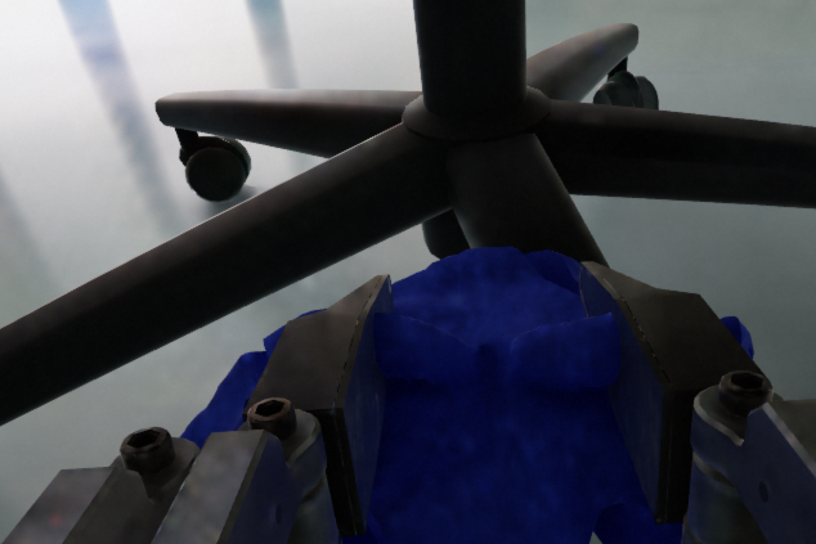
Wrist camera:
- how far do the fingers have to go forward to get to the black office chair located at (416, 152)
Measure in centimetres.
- 19.4cm
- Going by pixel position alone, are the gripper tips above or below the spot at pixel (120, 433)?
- above
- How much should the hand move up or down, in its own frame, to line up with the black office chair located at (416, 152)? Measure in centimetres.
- down by 1.6cm
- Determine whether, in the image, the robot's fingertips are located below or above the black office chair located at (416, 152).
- below
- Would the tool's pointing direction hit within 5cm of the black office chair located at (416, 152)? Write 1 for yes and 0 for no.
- 1
